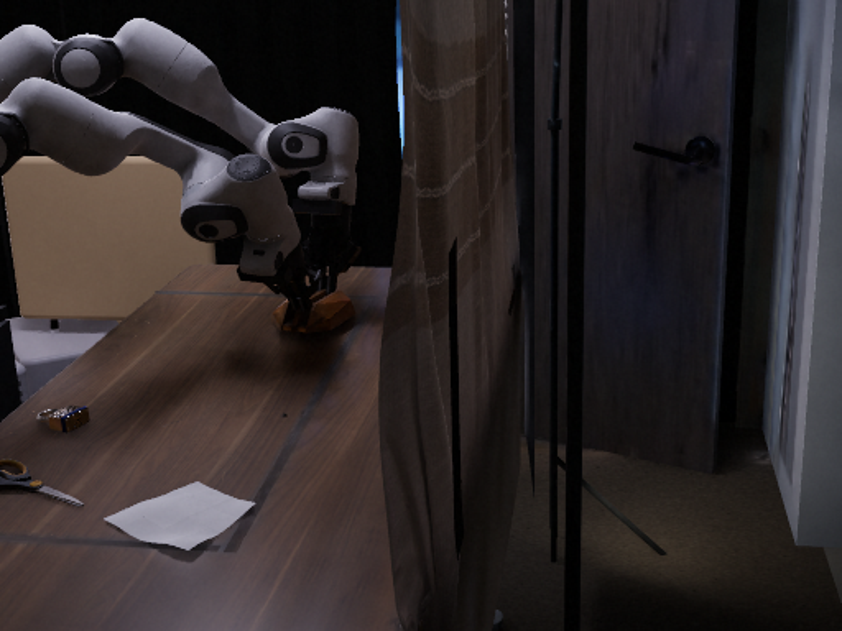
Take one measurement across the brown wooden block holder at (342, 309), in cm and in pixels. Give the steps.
Actual span ≈ 15.4 cm
Opposite edges: (271, 323), (351, 303)
Span in the image = √((351 - 271)² + (323 - 303)²) = 82 px
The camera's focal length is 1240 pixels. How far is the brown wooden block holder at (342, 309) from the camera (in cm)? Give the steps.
Depth = focal length × actual span / span in the image = 1240 × 15.4 / 82 = 232.9 cm
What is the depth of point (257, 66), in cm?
376.3
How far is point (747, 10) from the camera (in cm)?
361.3
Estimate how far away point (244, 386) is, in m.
2.048
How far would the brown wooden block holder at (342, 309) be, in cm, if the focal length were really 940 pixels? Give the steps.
Depth = focal length × actual span / span in the image = 940 × 15.4 / 82 = 176.5 cm
